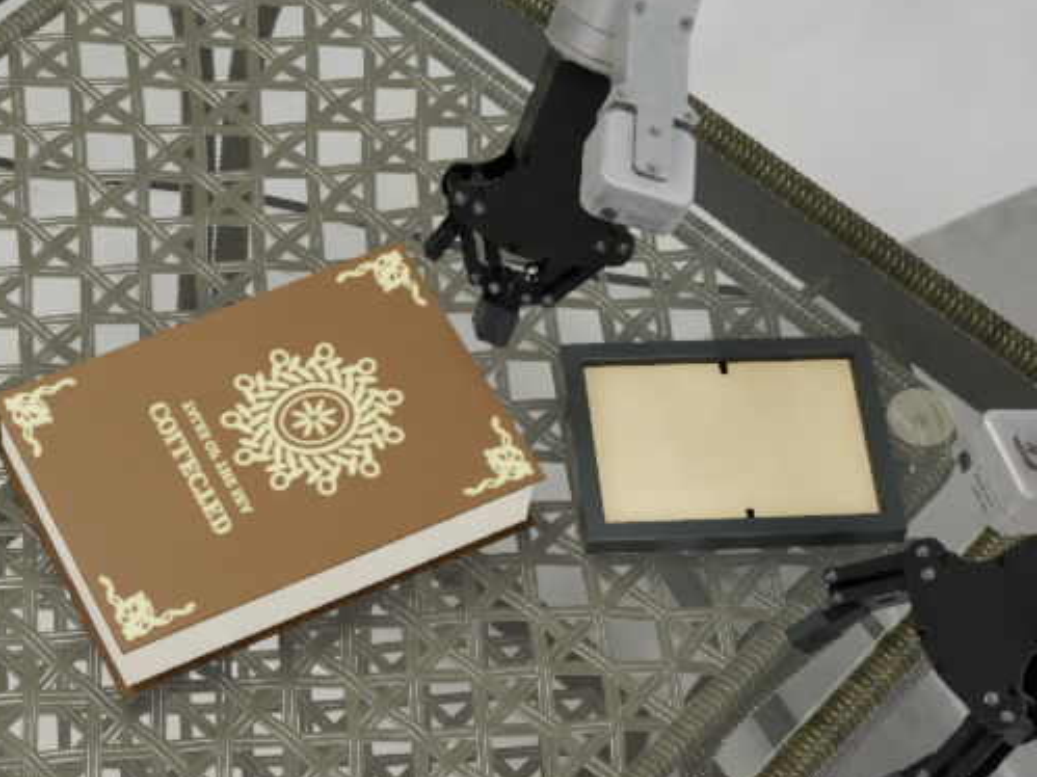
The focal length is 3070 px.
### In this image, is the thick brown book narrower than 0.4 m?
Yes.

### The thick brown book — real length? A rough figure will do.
0.2 m.

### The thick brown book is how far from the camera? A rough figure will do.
1.4 m.

